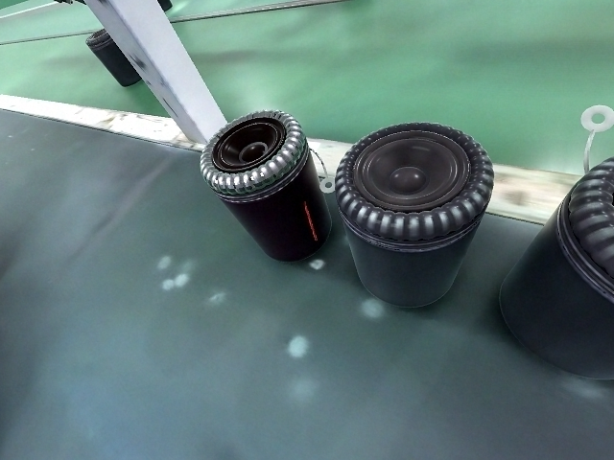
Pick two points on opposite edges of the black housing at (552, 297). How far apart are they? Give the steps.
Real size ≈ 6.3 cm
Endpoints: (527, 248), (595, 379)
Size in the image = √((595 - 527)² + (379 - 248)²) = 148 px
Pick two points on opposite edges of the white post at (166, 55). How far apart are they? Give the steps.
Real size ≈ 5.2 cm
Endpoints: (140, 75), (182, 44)
Size in the image = √((182 - 140)² + (75 - 44)²) = 52 px
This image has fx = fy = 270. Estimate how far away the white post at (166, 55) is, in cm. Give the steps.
Distance from the camera = focal length × real size / size in the image = 270 × 5.2 / 52 = 27.0 cm
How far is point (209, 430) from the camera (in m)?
0.156
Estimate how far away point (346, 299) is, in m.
0.177
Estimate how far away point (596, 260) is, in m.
0.079
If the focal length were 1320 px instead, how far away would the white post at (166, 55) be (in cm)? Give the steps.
Distance from the camera = focal length × real size / size in the image = 1320 × 5.2 / 52 = 132.0 cm
